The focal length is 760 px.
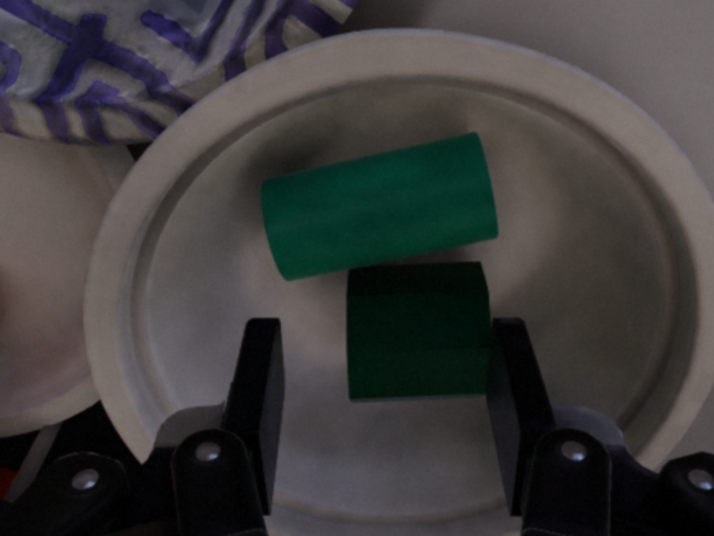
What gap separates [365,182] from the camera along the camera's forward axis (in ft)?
0.633

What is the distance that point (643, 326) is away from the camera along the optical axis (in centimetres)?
19.9

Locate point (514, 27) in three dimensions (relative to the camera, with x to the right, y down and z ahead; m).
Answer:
(0.042, -0.064, 0.203)

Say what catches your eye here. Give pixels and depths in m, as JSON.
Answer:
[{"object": "dark green block", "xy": [393, 318], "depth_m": 0.203}]

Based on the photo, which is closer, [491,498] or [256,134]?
[256,134]

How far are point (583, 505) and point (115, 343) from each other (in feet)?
0.380

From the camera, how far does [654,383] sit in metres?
0.199

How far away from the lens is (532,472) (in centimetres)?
11.9

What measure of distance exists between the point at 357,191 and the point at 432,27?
50 millimetres

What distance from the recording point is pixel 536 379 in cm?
14.2

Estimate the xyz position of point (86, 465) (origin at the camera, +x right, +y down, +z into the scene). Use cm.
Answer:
(-4.3, 3.1, 12.0)

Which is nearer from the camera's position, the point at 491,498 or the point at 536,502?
the point at 536,502

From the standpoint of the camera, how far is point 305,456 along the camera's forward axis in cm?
23.1

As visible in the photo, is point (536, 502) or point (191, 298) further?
point (191, 298)

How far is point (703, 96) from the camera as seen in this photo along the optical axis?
0.212 metres

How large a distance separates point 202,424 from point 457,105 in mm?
113

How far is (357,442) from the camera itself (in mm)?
241

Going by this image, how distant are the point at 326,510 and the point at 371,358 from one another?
5.3 centimetres
